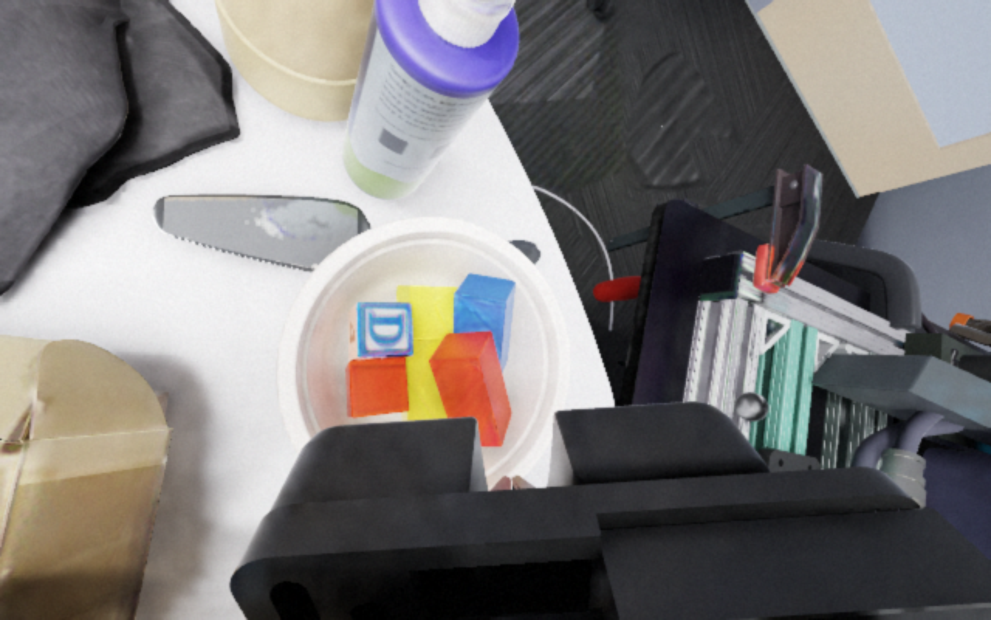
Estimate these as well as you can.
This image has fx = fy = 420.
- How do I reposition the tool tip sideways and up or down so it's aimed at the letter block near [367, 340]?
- Left by 6.9 cm, then up by 1.4 cm.
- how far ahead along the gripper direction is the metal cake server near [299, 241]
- 12.9 cm.
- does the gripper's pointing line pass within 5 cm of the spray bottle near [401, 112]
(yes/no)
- No.
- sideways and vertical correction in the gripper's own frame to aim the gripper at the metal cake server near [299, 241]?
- Left by 11.4 cm, then up by 5.1 cm.
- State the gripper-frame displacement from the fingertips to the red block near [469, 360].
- Left by 1.7 cm, then up by 0.6 cm, then forward by 7.2 cm.
